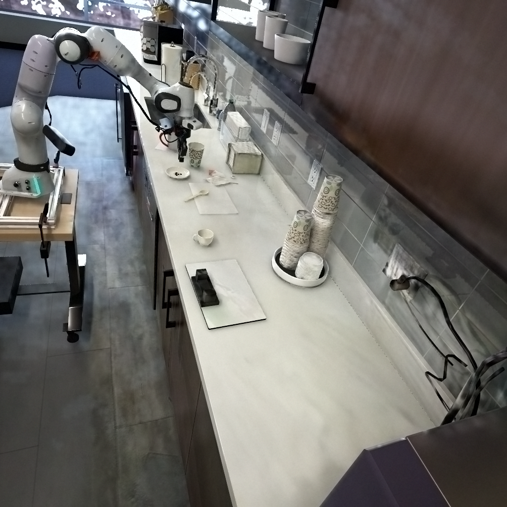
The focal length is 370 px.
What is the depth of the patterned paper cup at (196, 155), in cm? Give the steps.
Physical size ≈ 13.4 cm
Endpoints: (196, 142), (196, 167)
Size in the image = 167 − 142 = 25 px
Depth = focal length × physical size ÷ size in the image = 370 × 13.4 ÷ 25 = 198.3 cm
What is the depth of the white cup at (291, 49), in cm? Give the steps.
Physical size ≈ 10.9 cm
Endpoints: (274, 45), (306, 53)
Size in the image = √((306 − 274)² + (53 − 45)²) = 33 px
Depth = focal length × physical size ÷ size in the image = 370 × 10.9 ÷ 33 = 122.2 cm
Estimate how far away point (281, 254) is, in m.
1.41
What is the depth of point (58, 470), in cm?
152.3
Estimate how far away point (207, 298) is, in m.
1.19
